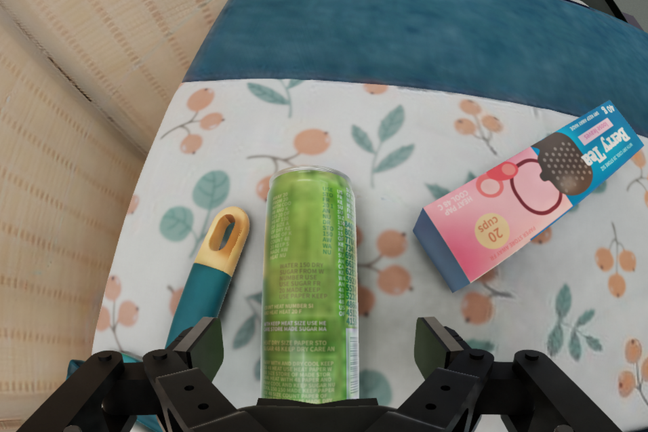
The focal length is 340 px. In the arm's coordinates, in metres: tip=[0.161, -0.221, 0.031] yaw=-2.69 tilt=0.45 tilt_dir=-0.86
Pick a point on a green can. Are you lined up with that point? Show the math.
Green can: pixel (326, 231)
Spot straight below the gripper: (323, 335)
Gap right in the image ≈ 0.001 m
Gap up in the image ≈ 0.055 m
Image right, in the arm's axes = (cos(yaw), sin(yaw)) = (cos(-2.69), sin(-2.69)) = (-0.900, -0.436)
Image up, in the arm's axes = (-sin(yaw), cos(yaw)) = (0.436, -0.900)
Move = gap right · image right + gap up · image up = 0.001 · (-0.900, -0.436) + 0.055 · (0.436, -0.900) = (0.023, -0.050) m
New position = tip + move = (0.161, -0.221) + (0.023, -0.050) = (0.184, -0.271) m
Distance to move = √(0.023² + (-0.050)²) = 0.055 m
Lined up (within 0.02 m)? 0.055 ≥ 0.02, so no
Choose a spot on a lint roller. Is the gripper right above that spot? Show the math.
Lint roller: pixel (191, 306)
Spot straight below the gripper: (323, 335)
Gap right in the image ≈ -0.090 m
Gap up in the image ≈ 0.016 m
Image right, in the arm's axes = (cos(yaw), sin(yaw)) = (cos(-2.69), sin(-2.69)) = (-0.900, -0.436)
Image up, in the arm's axes = (-sin(yaw), cos(yaw)) = (0.436, -0.900)
Move = gap right · image right + gap up · image up = -0.090 · (-0.900, -0.436) + 0.016 · (0.436, -0.900) = (0.088, 0.025) m
New position = tip + move = (0.161, -0.221) + (0.088, 0.025) = (0.249, -0.196) m
Distance to move = √(0.088² + 0.025²) = 0.091 m
Lined up (within 0.02 m)? 0.091 ≥ 0.02, so no
